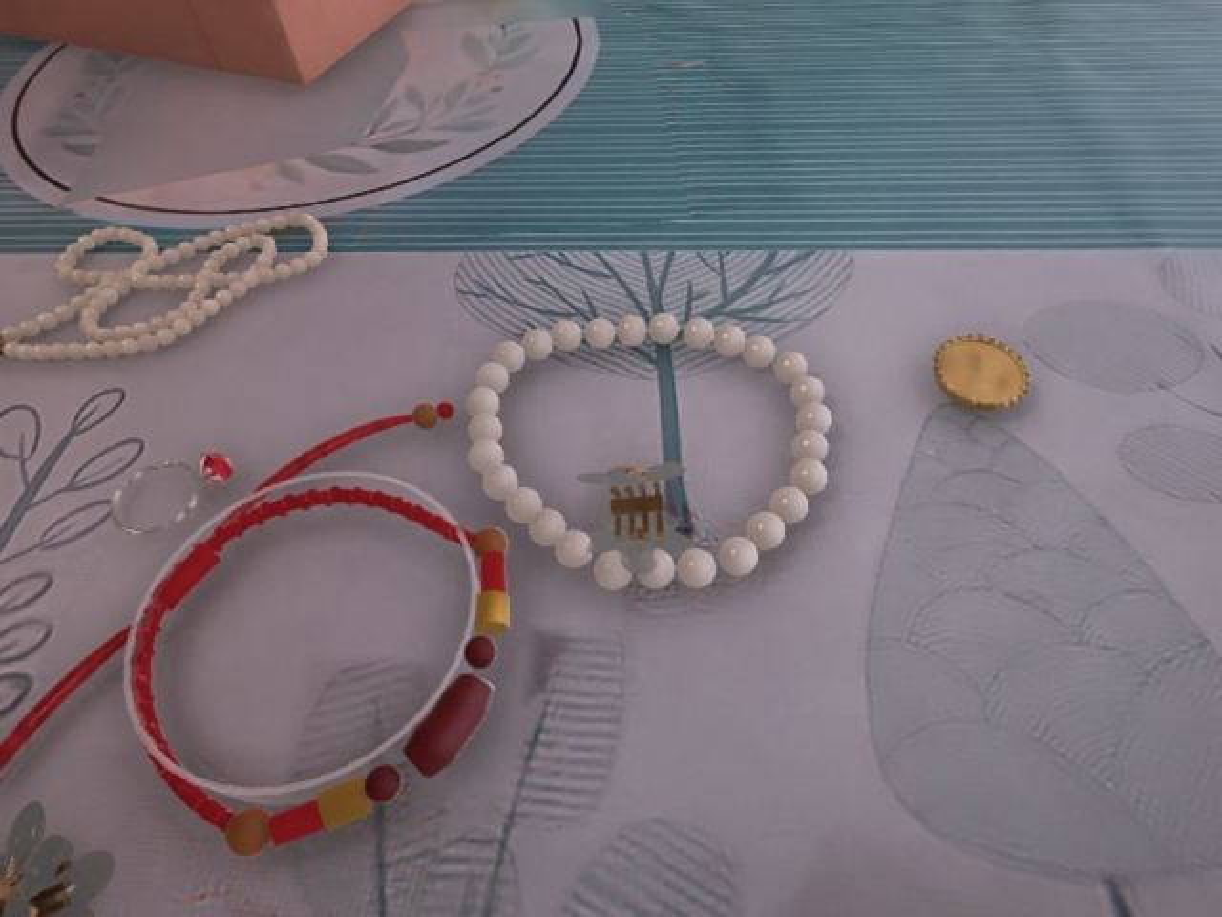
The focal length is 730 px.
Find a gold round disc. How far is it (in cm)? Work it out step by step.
Pixel: (972, 381)
Edge pixels: (934, 372), (1030, 372)
Apparent span = 1030 - 934 = 96 px
True span ≈ 2.0 cm
Distance from the camera = focal length * true span / apparent span = 730 * 2.0 / 96 = 15.2 cm
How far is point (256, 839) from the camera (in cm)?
10.3
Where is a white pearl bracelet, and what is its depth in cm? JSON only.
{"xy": [484, 409], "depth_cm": 15.7}
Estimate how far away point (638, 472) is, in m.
0.138
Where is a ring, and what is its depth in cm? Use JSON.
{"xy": [201, 472], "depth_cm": 14.8}
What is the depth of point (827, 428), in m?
0.152
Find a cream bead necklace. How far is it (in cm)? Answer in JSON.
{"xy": [251, 277], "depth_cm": 19.0}
